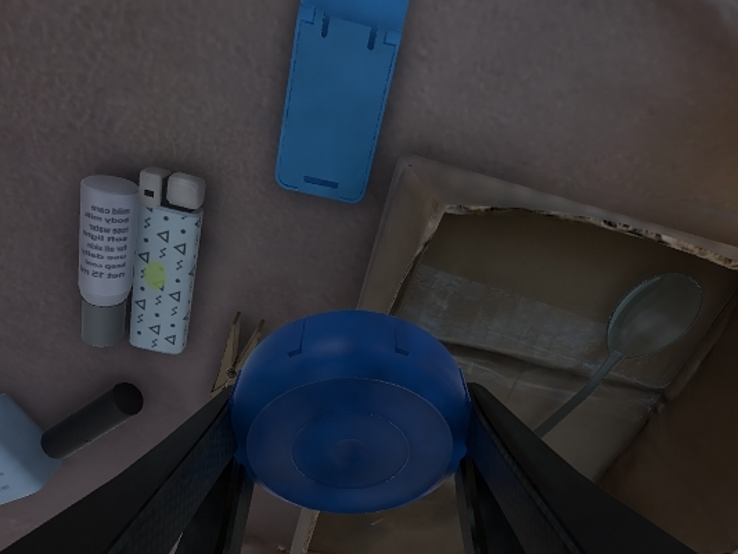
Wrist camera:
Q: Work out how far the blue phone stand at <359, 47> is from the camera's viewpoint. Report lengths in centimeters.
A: About 15.5 cm.
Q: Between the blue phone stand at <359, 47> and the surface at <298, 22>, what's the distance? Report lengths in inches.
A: The distance is about 0.9 in.
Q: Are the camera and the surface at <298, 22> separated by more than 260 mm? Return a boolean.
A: False
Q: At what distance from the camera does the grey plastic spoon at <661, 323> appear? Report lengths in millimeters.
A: Looks like 209 mm.
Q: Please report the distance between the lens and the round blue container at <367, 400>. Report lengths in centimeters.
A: It's about 7.9 cm away.
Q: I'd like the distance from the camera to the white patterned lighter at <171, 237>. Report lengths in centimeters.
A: It's roughly 17.6 cm from the lens.
